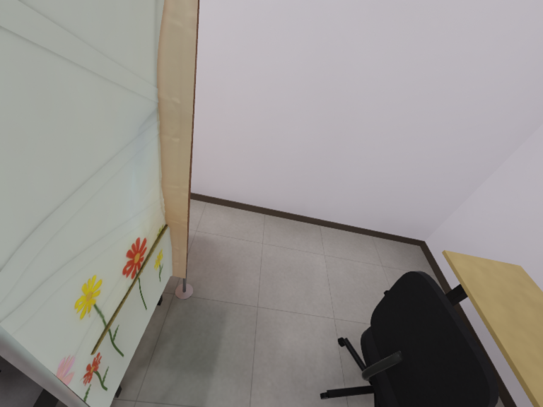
In camera coordinates, the light tan panel near x=172, y=47 has a depth of 75.3 cm.
Between the spot at pixel x=113, y=83 and the spot at pixel x=177, y=352, the one closer to the camera is the spot at pixel x=113, y=83.
The spot at pixel x=116, y=174 has a depth from the camera of 73.3 cm.
Between the spot at pixel x=148, y=369 and the spot at pixel x=442, y=356, the one that comes first in depth is the spot at pixel x=442, y=356.
From where the picture was taken, the spot at pixel x=461, y=338 is about 77.4 cm away.
Looking through the camera, the spot at pixel x=88, y=174 is about 61.1 cm away.
In the real scene, the spot at pixel x=113, y=83 and the light tan panel near x=172, y=47 are separated by 23.7 cm, point to point.
